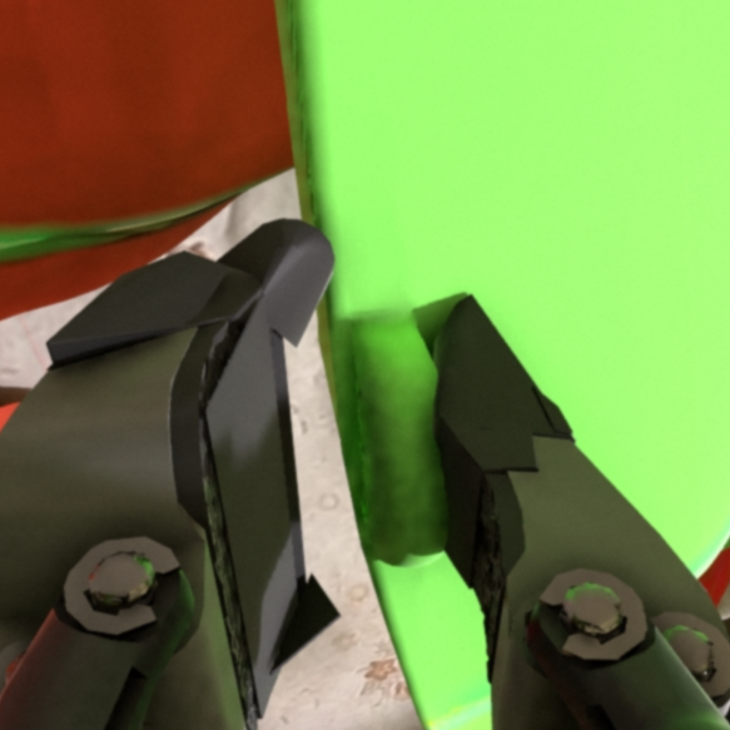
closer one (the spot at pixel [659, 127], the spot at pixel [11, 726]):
The spot at pixel [11, 726].
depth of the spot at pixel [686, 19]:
13.4cm.
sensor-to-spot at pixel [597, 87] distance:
12.6cm.
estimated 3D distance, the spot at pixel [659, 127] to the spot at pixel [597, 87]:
1.5cm.
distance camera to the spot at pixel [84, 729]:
6.4cm.
